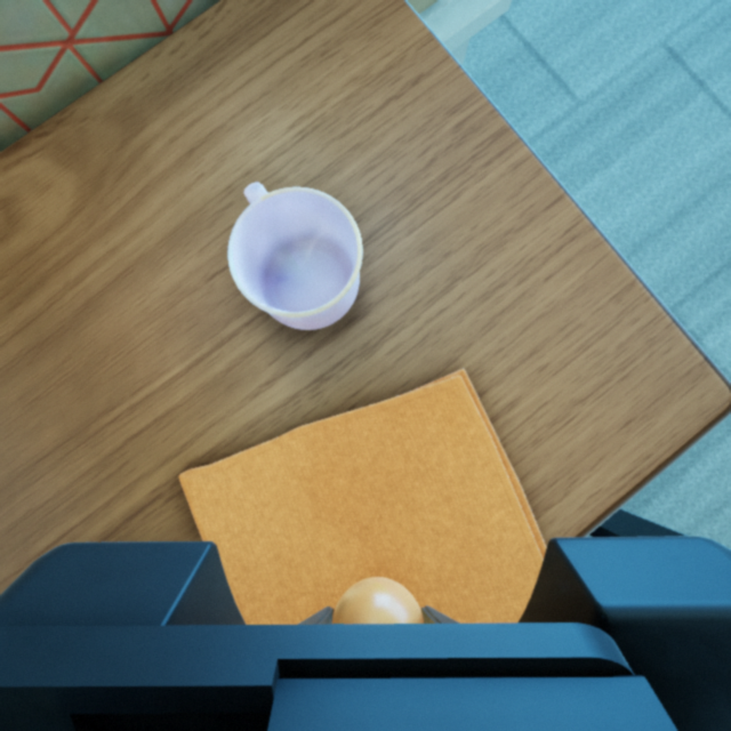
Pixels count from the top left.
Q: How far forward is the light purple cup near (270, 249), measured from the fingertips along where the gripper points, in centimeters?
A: 9.7
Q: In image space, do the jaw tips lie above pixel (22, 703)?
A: yes
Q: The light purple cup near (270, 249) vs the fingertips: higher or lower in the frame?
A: higher
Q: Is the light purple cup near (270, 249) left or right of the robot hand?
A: left
